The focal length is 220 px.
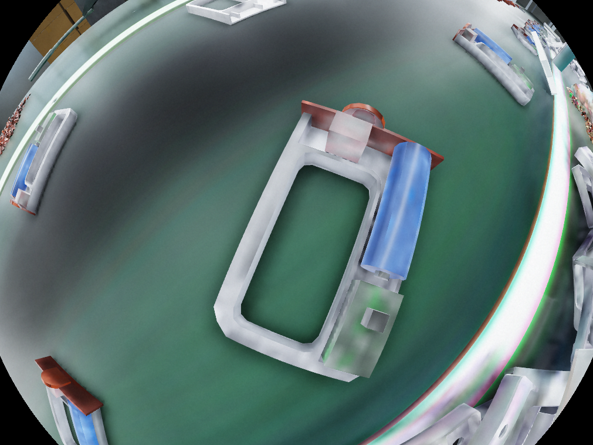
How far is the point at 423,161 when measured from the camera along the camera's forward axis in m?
0.08

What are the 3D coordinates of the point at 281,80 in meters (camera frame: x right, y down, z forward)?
(-0.009, -0.082, 0.112)

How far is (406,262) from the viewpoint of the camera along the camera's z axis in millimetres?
68

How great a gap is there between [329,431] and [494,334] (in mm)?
95

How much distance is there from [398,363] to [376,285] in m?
0.04

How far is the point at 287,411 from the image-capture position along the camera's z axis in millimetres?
72

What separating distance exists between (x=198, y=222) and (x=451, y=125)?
15.0 centimetres

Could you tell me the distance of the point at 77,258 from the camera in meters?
0.09

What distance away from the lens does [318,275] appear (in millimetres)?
86

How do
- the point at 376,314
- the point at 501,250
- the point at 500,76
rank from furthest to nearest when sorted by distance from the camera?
the point at 500,76
the point at 501,250
the point at 376,314

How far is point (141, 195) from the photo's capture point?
0.10 m

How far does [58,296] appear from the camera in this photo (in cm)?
8.2

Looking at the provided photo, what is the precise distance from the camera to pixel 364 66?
0.379ft

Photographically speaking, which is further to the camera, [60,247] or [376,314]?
[60,247]

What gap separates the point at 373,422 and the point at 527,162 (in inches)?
7.83

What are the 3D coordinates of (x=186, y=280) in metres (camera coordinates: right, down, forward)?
(-0.047, 0.025, 0.086)

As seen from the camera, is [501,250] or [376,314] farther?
[501,250]
